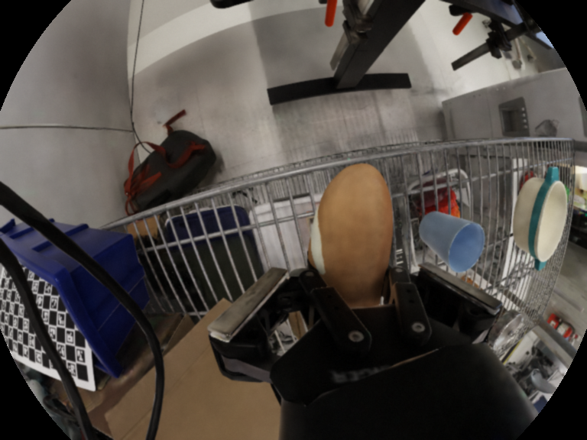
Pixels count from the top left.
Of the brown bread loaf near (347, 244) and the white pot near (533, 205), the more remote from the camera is the white pot.
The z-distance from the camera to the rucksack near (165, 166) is 70cm.
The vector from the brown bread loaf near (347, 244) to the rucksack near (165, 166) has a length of 81cm.
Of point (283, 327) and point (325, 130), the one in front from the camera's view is point (325, 130).
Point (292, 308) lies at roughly 12cm from the camera.
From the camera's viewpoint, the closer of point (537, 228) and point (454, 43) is point (537, 228).
